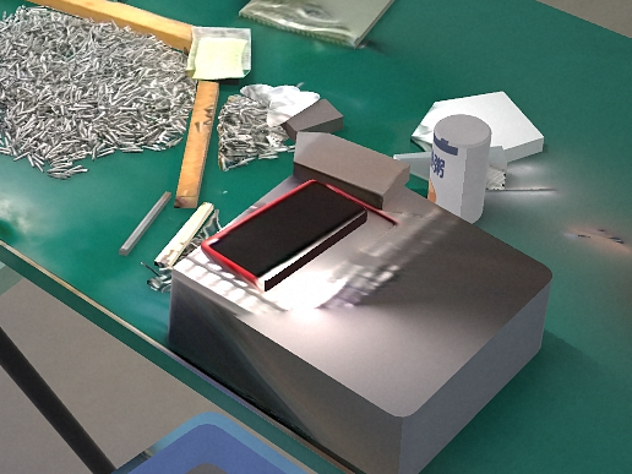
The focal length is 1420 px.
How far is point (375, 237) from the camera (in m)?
1.510
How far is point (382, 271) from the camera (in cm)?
146.7
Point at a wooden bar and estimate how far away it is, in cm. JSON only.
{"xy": [196, 151], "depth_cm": 177.3}
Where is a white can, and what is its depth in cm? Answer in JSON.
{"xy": [453, 169], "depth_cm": 162.6}
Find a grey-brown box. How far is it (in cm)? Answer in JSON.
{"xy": [325, 159], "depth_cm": 158.0}
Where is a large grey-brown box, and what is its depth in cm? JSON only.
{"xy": [403, 308], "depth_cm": 142.4}
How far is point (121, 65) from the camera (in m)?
1.917
